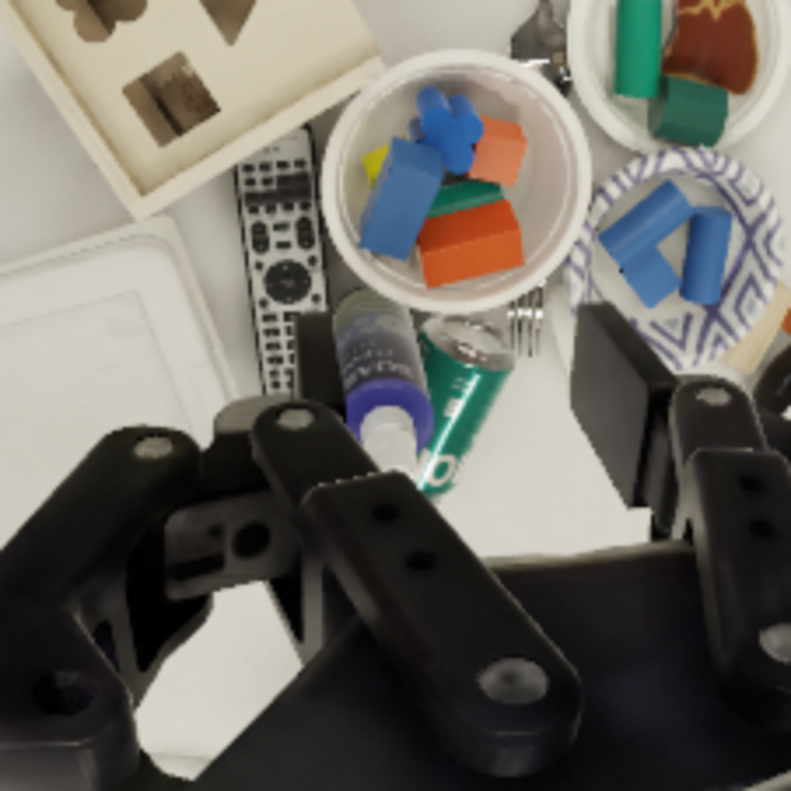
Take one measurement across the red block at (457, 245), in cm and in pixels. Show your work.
Actual span ≈ 6.1 cm
Endpoints: (417, 256), (520, 230)
Span in the image = √((520 - 417)² + (256 - 230)²) = 106 px
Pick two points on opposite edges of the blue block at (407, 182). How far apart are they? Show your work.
Actual span ≈ 6.7 cm
Endpoints: (379, 254), (423, 144)
Span in the image = √((423 - 379)² + (254 - 144)²) = 118 px
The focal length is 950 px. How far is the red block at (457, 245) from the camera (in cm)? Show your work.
Depth = focal length × actual span / span in the image = 950 × 6.1 / 106 = 54.7 cm
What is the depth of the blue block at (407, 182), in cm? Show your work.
Depth = focal length × actual span / span in the image = 950 × 6.7 / 118 = 53.9 cm
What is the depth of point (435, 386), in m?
0.570
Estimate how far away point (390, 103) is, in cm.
55.9
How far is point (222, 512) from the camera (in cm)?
11.6
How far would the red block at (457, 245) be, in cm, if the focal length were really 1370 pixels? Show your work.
Depth = focal length × actual span / span in the image = 1370 × 6.1 / 106 = 78.8 cm
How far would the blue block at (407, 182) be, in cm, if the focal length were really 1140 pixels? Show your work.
Depth = focal length × actual span / span in the image = 1140 × 6.7 / 118 = 64.7 cm
